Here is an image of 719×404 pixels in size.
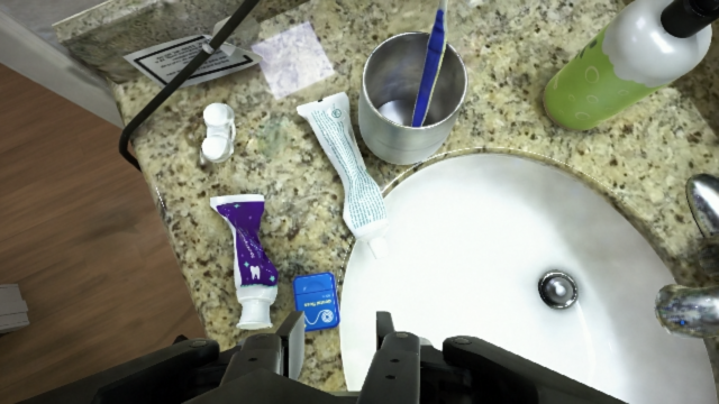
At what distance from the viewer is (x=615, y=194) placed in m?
0.355

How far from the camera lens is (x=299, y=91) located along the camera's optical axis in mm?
379

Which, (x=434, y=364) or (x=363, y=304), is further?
(x=363, y=304)

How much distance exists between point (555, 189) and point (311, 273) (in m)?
0.310

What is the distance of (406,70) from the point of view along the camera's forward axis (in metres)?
0.325

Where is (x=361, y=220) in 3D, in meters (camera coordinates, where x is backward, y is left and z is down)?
(-0.323, -0.002, 0.017)

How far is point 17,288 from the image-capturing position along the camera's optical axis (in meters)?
1.166

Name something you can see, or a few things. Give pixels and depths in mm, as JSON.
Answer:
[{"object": "white tube", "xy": [365, 196], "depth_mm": 328}, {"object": "green soap bottle", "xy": [634, 34], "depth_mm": 251}, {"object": "power cord", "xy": [176, 83], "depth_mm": 324}, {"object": "metal tap", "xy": [695, 310], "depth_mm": 266}]

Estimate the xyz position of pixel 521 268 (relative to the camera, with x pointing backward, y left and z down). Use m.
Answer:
(-0.493, -0.227, 0.094)

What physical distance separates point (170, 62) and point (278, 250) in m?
0.211

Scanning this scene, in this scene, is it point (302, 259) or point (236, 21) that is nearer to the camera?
point (236, 21)

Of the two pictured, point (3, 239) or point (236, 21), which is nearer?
point (236, 21)

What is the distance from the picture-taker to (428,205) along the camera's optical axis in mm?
458

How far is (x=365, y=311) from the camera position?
42.3 cm

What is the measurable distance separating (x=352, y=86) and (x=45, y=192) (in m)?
1.379

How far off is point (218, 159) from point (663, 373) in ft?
1.808

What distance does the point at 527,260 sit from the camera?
0.494m

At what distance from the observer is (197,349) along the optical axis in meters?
0.105
